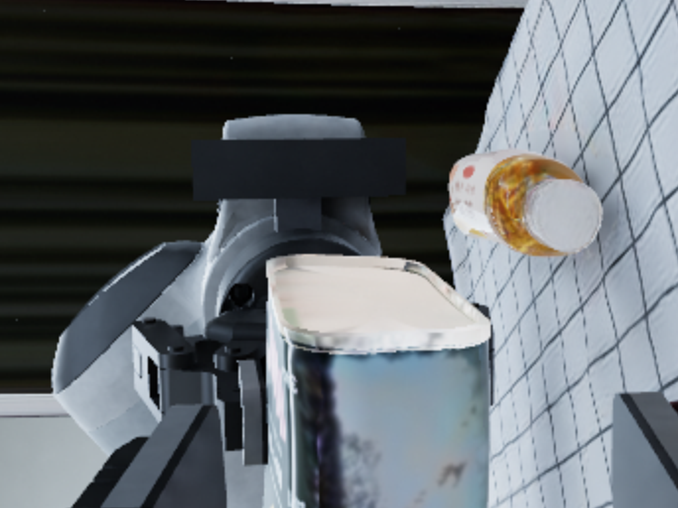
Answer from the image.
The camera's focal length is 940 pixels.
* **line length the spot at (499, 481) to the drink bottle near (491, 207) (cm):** 34.5
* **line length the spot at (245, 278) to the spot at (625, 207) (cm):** 20.9
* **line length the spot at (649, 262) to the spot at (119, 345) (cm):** 26.4
